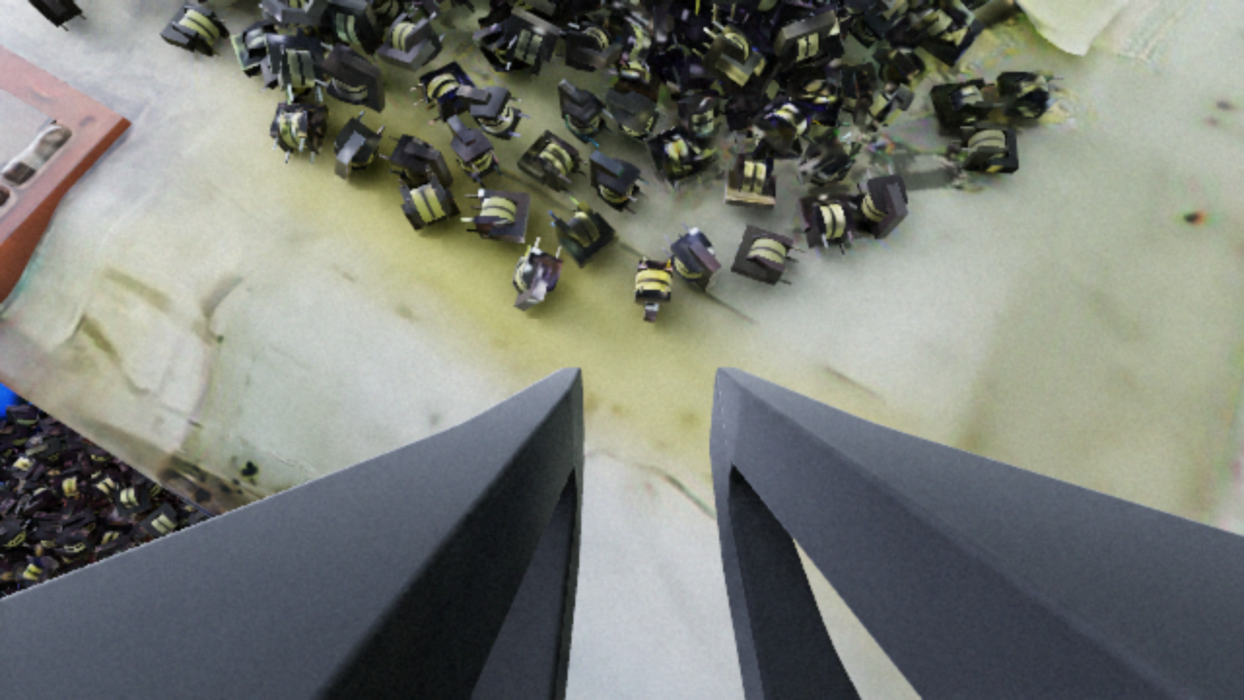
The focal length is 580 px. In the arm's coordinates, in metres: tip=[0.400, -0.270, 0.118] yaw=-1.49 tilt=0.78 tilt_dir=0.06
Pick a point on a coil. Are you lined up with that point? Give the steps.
Coil: pixel (656, 277)
Going straight down, the gripper lands at: (630, 463)
Error right in the image ~ 0.007 m
Error up in the image ~ 0.051 m
Image right, in the arm's axes = (cos(yaw), sin(yaw)) = (cos(-1.49), sin(-1.49)) = (0.081, -0.997)
Image up, in the arm's axes = (-sin(yaw), cos(yaw)) = (0.997, 0.081)
Move = error right * image right + error up * image up = 0.007 * (0.081, -0.997) + 0.051 * (0.997, 0.081) = (0.051, -0.003) m
New position = tip + move = (0.400, -0.270) + (0.051, -0.003) = (0.451, -0.273) m
Length of the move = sqrt(0.051**2 + (-0.003)**2) = 0.051 m
Lined up (within 0.02 m)? 0.051 >= 0.02, so no
